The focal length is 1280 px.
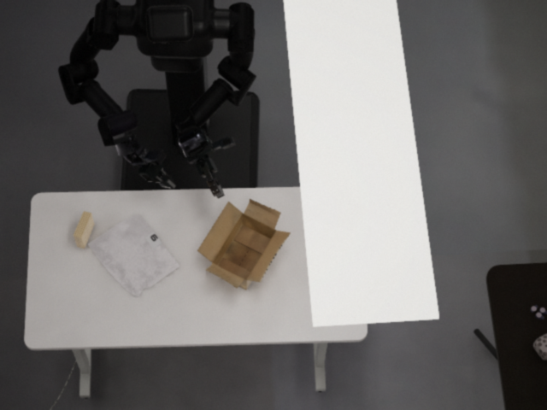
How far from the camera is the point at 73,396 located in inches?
203.75

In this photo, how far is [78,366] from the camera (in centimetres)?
523.0

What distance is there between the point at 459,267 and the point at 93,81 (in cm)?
185.6

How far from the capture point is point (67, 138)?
18.639 feet

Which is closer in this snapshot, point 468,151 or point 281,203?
point 281,203

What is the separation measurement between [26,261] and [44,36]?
1127 mm

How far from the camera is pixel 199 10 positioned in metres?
4.222

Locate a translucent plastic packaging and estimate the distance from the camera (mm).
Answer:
[131, 264], 4562 mm

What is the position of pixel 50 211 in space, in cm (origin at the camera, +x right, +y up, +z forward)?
(-80.6, -2.3, 464.8)

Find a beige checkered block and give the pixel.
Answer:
(83, 237)

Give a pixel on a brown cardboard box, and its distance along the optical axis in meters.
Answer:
(234, 254), 4.586 meters

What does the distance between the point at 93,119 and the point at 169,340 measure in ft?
5.244

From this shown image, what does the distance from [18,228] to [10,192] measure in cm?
17.7

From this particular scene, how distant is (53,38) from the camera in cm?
590.6

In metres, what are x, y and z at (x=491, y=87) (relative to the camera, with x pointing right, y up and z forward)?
(0.994, 0.535, 5.841)

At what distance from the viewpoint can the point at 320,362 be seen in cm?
510.0

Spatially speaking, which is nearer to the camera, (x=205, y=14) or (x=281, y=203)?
(x=205, y=14)

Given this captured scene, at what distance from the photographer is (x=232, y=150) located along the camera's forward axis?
541.5 centimetres

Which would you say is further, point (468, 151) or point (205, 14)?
point (468, 151)

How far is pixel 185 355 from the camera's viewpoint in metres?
5.260
